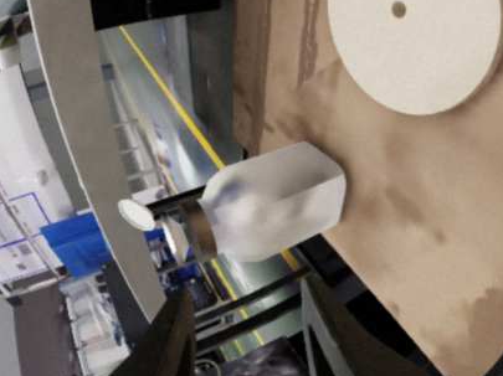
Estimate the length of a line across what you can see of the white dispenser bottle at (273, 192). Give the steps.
True size ≈ 6.5 cm
Opposite edges: (259, 156), (293, 245)
Size in pixels = sqrt((293 - 259)^2 + (245 - 156)^2) = 95 px
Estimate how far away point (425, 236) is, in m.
0.157
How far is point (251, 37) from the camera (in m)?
0.267
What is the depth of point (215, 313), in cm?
94.6
